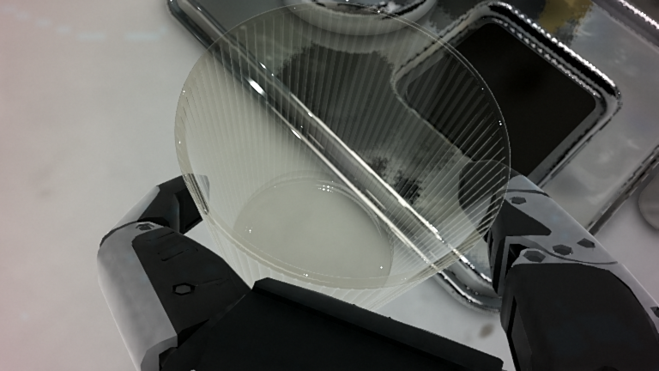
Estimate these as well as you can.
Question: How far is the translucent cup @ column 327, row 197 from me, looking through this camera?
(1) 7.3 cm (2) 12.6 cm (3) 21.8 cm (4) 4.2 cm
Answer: 3

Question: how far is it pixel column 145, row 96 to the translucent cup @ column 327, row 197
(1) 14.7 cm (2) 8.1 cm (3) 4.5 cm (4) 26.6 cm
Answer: 1

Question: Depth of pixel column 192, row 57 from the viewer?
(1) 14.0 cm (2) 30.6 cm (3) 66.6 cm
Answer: 2

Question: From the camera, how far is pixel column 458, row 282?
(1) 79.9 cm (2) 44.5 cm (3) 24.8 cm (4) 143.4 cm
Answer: 3

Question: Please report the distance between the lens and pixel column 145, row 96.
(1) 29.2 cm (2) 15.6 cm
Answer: 1

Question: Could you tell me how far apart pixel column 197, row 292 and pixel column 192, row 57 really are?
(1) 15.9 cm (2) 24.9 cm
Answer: 2

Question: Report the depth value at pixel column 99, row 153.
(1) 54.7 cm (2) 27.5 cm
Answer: 2

